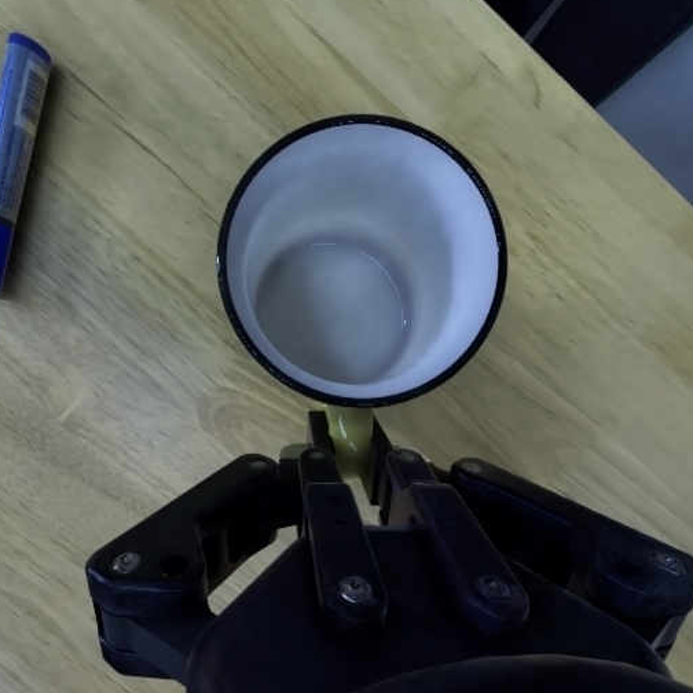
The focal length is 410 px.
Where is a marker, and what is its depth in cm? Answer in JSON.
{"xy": [24, 65], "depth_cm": 20.0}
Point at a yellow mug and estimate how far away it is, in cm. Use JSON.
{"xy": [381, 293], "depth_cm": 21.1}
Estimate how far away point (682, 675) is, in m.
0.250
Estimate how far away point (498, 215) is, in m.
0.134
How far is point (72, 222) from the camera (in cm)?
22.4
